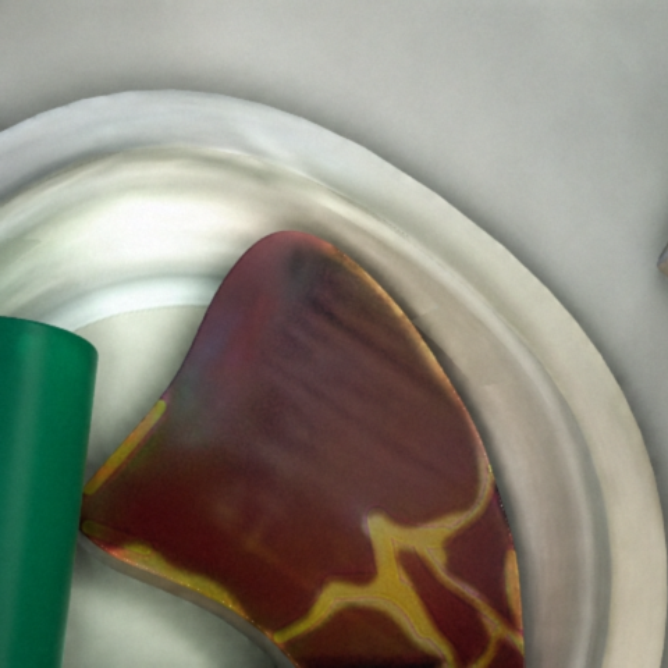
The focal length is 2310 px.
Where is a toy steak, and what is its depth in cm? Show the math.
Location: (274, 429)
Edges: (175, 375), (521, 609)
Span in the image = √((521 − 175)² + (609 − 375)²) = 418 px
Real span ≈ 6.9 cm
Depth = focal length × real span / span in the image = 2310 × 6.9 / 418 = 38.1 cm
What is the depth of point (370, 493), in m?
0.383
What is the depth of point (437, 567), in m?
0.382
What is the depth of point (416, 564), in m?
0.381
